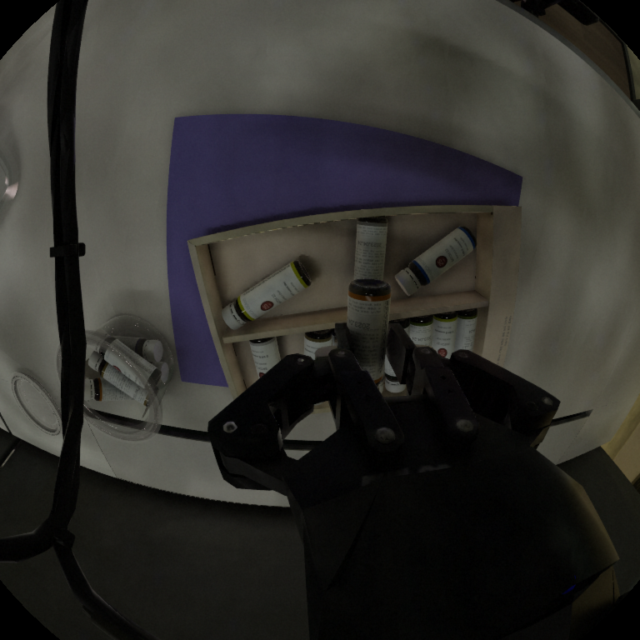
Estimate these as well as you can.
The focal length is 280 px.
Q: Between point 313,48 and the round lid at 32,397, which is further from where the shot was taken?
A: round lid at 32,397
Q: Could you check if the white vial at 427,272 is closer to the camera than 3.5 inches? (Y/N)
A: N
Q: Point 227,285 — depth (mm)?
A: 237
